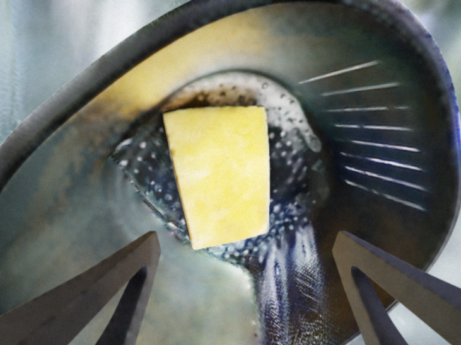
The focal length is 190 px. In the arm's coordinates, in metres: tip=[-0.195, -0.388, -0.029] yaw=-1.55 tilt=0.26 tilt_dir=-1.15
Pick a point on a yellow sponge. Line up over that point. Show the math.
Yellow sponge: pixel (229, 200)
Where the gripper would land: (222, 186)
Offset right in the picture ≈ 0.006 m
Offset up in the picture ≈ -0.013 m
Picture right, in the arm's axes = (cos(yaw), sin(yaw)) = (cos(-1.55), sin(-1.55)) = (0.021, -1.000)
Picture up, in the arm's axes = (-sin(yaw), cos(yaw)) = (1.000, 0.021)
Move = offset right × picture right + offset up × picture up = 0.006 × (0.021, -1.000) + (-0.013) × (1.000, 0.021) = (-0.013, -0.006) m
Goal = tip + move = (-0.195, -0.388) + (-0.013, -0.006) = (-0.208, -0.394) m
Length of the move = √((-0.013)² + (-0.006)²) = 0.014 m
Lined up already (within 0.02 m)? 0.014 < 0.02, so yes
